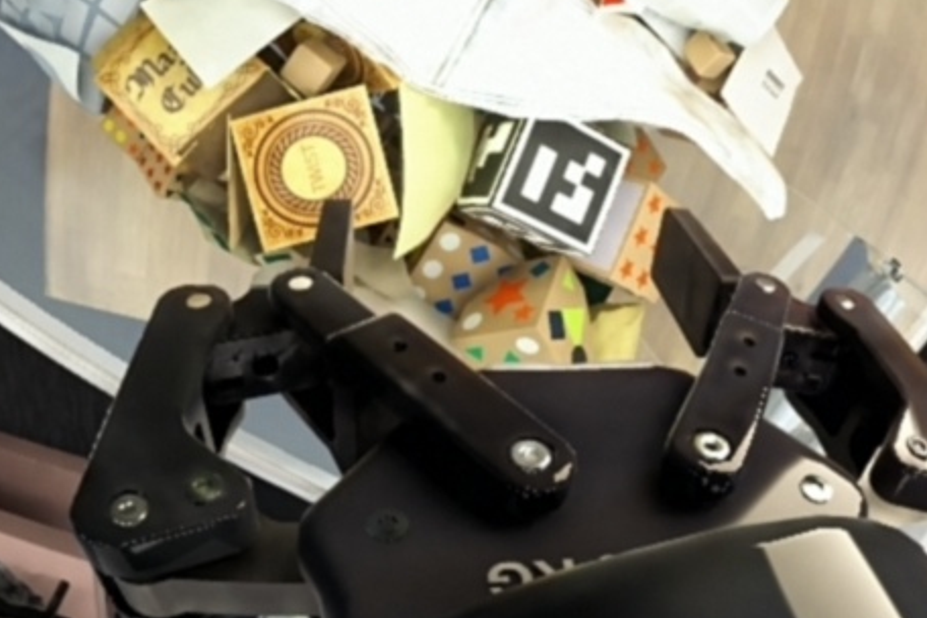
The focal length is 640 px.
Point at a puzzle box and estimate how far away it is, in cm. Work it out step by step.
Position in the image: (291, 183)
Endpoints: (229, 186), (381, 153)
Span in pixels = √((381 - 229)² + (186 - 153)²) = 156 px
Physical span ≈ 6.8 cm
Depth = focal length · physical span / span in pixels = 640 · 6.8 / 156 = 27.9 cm
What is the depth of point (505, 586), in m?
0.07
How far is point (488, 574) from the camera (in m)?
0.07
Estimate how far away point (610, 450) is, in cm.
8.3
